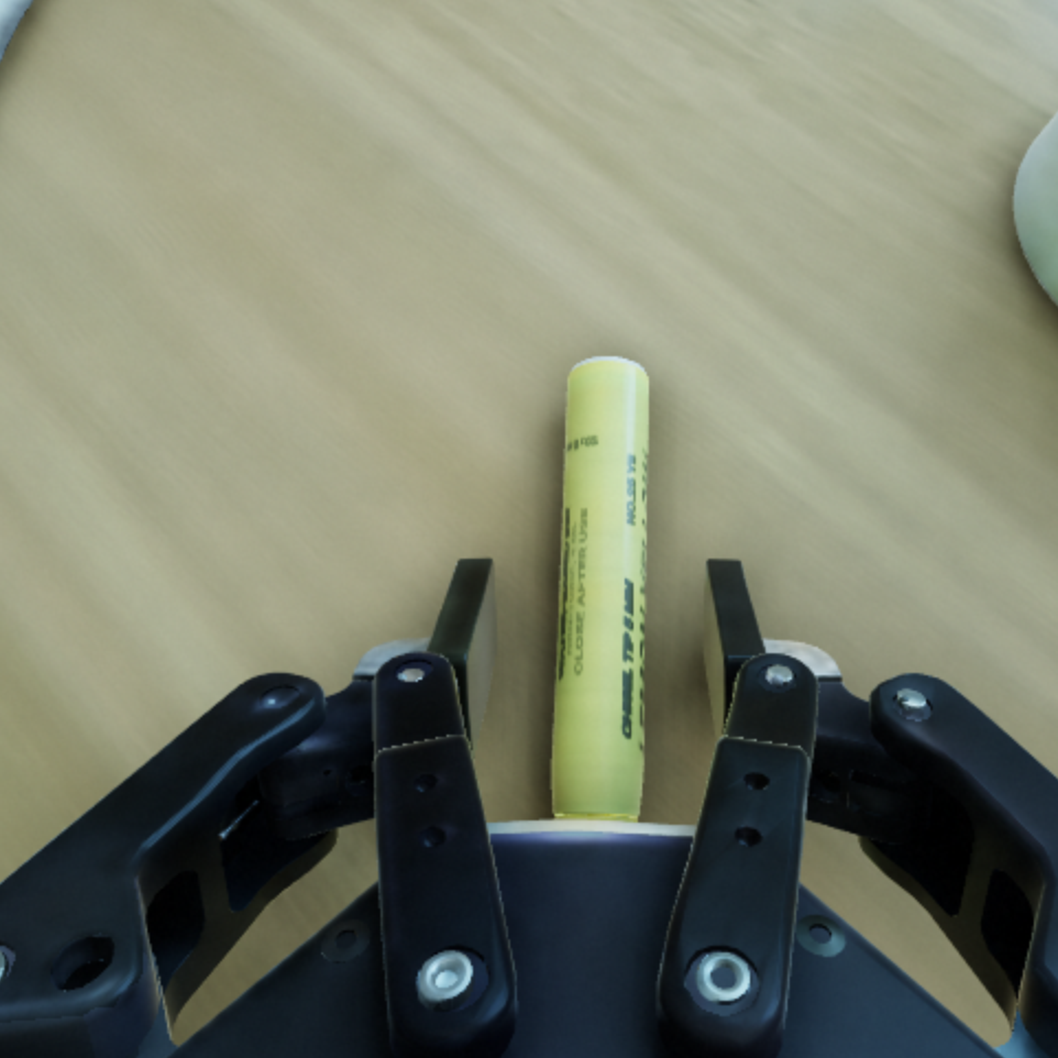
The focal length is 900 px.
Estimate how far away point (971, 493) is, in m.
0.20
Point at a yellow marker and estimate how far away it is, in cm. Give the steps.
Position in the image: (590, 612)
Edge pixels: (597, 815), (603, 356)
Span in pixels = sqrt((603 - 597)**2 + (815 - 356)**2) = 459 px
Real span ~ 9.1 cm
Depth = focal length * real span / span in pixels = 900 * 9.1 / 459 = 17.8 cm
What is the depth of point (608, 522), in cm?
17.9
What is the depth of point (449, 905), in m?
0.09
